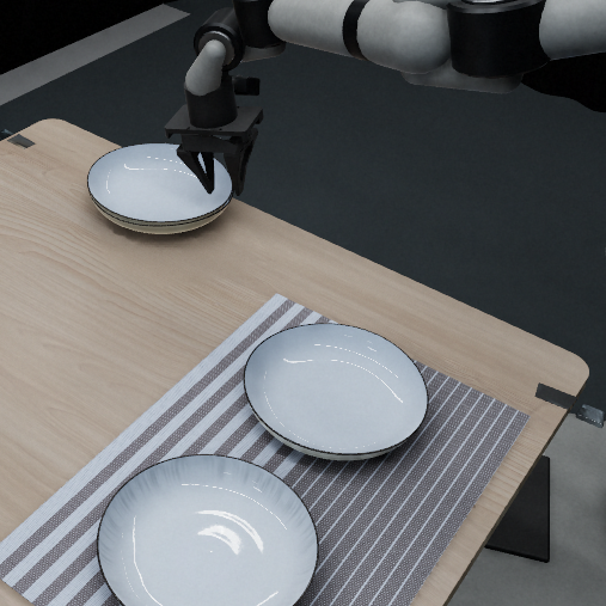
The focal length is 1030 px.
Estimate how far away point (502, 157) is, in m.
2.76
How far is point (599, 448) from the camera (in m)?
1.63
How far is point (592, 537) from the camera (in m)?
1.48
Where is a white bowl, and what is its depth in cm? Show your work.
Position in the image: (232, 558)
Edges: (97, 549), (319, 549)
Span in the image = 319 - 97 = 222 px
Physical span ≈ 18.1 cm
Distance = focal length * physical span / span in the image = 1030 * 18.1 / 222 = 84.0 cm
